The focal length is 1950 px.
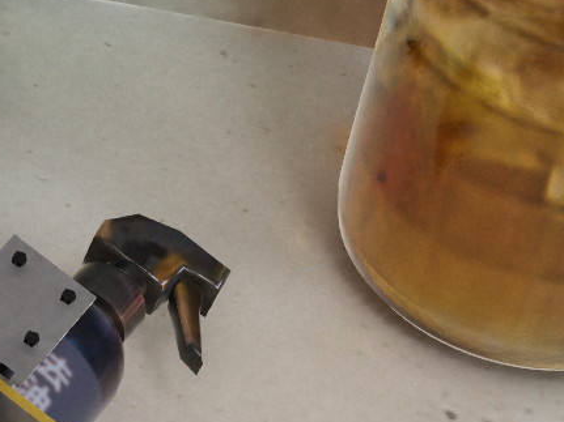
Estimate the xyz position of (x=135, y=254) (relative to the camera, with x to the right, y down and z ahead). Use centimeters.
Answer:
(-5.3, 1.5, 69.7)

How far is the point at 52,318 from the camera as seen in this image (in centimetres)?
49.6

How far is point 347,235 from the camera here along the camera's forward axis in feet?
2.538

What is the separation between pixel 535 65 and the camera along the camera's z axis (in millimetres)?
662

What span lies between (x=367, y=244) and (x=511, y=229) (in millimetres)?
72

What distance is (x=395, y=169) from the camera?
0.728m

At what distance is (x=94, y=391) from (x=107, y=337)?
0.020 m

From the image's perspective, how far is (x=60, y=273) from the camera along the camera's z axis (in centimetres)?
50.3

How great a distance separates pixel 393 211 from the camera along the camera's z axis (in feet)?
2.414

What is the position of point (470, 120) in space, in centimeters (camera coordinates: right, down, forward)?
(6.6, -3.2, 68.9)

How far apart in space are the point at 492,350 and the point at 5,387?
364mm

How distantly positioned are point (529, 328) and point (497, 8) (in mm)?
133

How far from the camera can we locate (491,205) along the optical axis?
2.305ft

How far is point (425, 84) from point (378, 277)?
0.092m

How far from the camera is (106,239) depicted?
69.6 centimetres

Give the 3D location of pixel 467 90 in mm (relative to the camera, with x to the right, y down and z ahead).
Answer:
(65, -42, 685)

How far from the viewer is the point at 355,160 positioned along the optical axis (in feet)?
2.497
